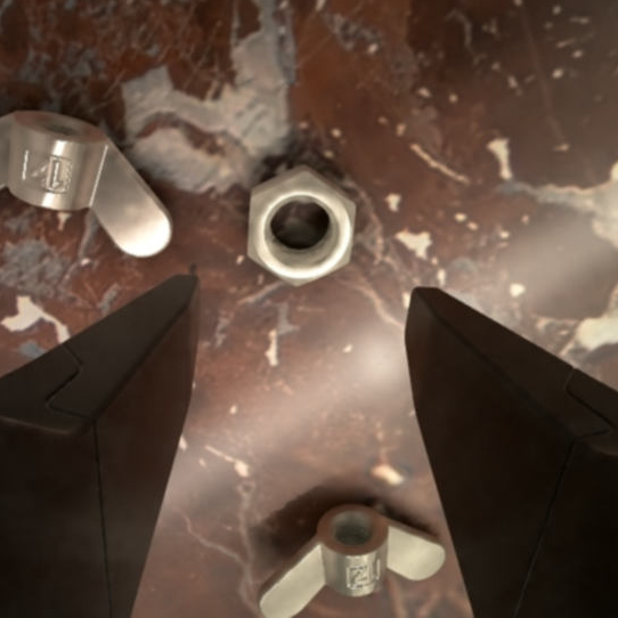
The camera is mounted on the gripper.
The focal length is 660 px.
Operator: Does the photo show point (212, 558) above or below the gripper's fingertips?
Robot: Below.
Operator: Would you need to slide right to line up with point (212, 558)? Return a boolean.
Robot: False
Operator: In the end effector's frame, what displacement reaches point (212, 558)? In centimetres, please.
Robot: 2 cm left, 10 cm down, 4 cm forward.
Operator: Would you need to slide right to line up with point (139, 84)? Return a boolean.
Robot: False
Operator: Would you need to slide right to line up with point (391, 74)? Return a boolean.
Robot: True
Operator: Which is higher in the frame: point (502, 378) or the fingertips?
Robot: The fingertips.
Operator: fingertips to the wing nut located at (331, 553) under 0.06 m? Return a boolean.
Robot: False
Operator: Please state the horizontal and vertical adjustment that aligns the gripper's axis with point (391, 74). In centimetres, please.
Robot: 2 cm right, 3 cm up.
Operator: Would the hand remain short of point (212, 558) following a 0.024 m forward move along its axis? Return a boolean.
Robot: True
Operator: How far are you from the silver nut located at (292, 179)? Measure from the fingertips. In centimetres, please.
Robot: 4 cm.
